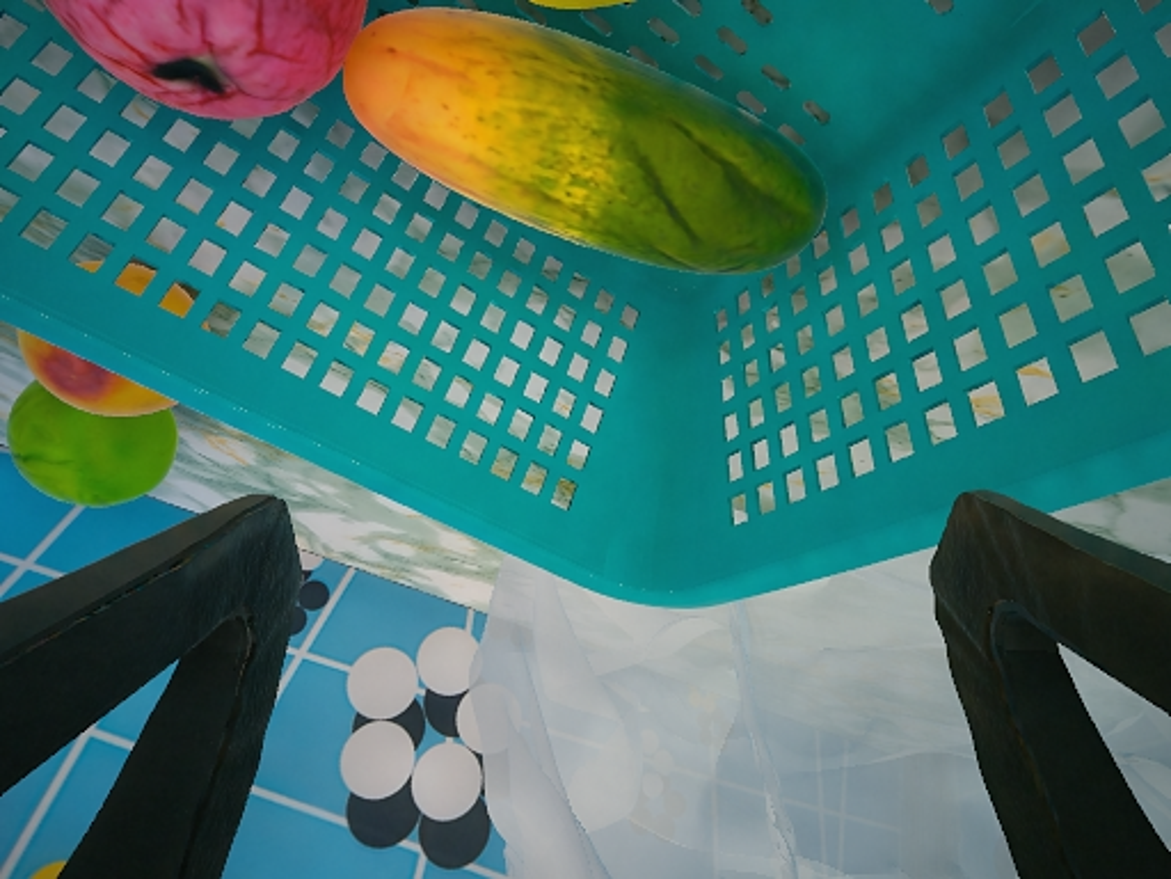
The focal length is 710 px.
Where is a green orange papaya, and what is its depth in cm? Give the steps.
Pixel: (595, 106)
Edge pixels: (350, 49), (814, 235)
Apparent span = sqrt((814 - 350)**2 + (235 - 49)**2) = 500 px
True span ~ 11.8 cm
Distance = focal length * true span / apparent span = 710 * 11.8 / 500 = 16.8 cm
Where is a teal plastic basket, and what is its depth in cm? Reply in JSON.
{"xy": [664, 445], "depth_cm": 23.4}
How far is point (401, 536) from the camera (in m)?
0.498
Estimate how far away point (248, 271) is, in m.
0.301
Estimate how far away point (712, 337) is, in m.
0.236
